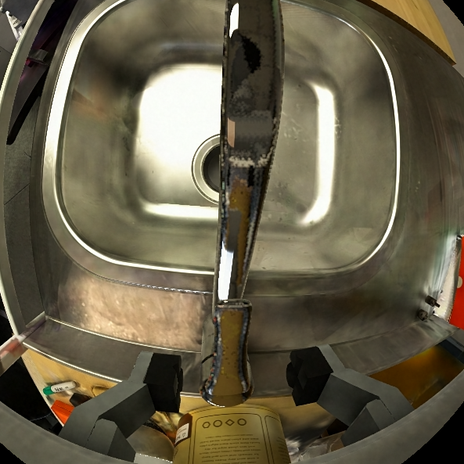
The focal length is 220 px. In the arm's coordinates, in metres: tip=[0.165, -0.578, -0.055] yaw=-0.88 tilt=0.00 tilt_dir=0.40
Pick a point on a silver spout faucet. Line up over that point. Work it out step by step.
Silver spout faucet: pixel (238, 209)
Spot straight below the gripper: (231, 322)
Gap right in the image ≈ 0.004 m
Gap up in the image ≈ 0.055 m
Image right, in the arm's axes = (cos(yaw), sin(yaw)) = (cos(-0.88), sin(-0.88)) = (0.637, -0.771)
Image up, in the arm's axes = (-sin(yaw), cos(yaw)) = (0.771, 0.637)
Move = gap right · image right + gap up · image up = 0.004 · (0.637, -0.771) + 0.055 · (0.771, 0.637) = (0.045, 0.032) m
Target = tip + move = (0.165, -0.578) + (0.045, 0.032) = (0.210, -0.546) m
Distance to move = √(0.045² + 0.032²) = 0.055 m
Already lined up (within 0.02 m)? 0.055 ≥ 0.02, so no
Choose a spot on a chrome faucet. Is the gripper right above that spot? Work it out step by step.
Chrome faucet: pixel (232, 317)
Spot straight below the gripper: (231, 322)
Gap right in the image ≈ 0.001 m
Gap up in the image ≈ 0.004 m
Image right, in the arm's axes = (cos(yaw), sin(yaw)) = (cos(-0.88), sin(-0.88)) = (0.637, -0.771)
Image up, in the arm's axes = (-sin(yaw), cos(yaw)) = (0.771, 0.637)
Move = gap right · image right + gap up · image up = 0.001 · (0.637, -0.771) + 0.004 · (0.771, 0.637) = (0.004, 0.002) m
Target = tip + move = (0.165, -0.578) + (0.004, 0.002) = (0.169, -0.576) m
Distance to move = √(0.004² + 0.002²) = 0.004 m
Lined up (within 0.02 m)? 0.004 < 0.02, so yes
